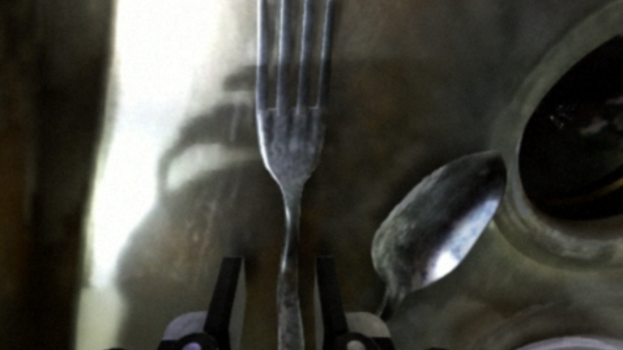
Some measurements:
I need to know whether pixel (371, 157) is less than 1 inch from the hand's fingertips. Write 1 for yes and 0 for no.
0
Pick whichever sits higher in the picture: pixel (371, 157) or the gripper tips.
Pixel (371, 157) is higher in the picture.
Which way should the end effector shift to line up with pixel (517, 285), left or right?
Measured against the claw, pixel (517, 285) lies right.
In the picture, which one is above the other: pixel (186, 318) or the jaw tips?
In the picture, the jaw tips are above pixel (186, 318).
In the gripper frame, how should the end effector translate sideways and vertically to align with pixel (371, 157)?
The sideways and vertical offset from the gripper's axis to pixel (371, 157) is 3.3 centimetres to the right and 4.6 centimetres up.
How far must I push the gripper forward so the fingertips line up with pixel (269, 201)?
The along-axis distance from the fingertips to pixel (269, 201) works out to 0.5 centimetres.
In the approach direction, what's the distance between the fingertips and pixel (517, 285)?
Along where the gripper points, the separation between its tips and pixel (517, 285) is 0.6 centimetres.
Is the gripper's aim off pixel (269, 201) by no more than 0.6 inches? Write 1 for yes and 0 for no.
0
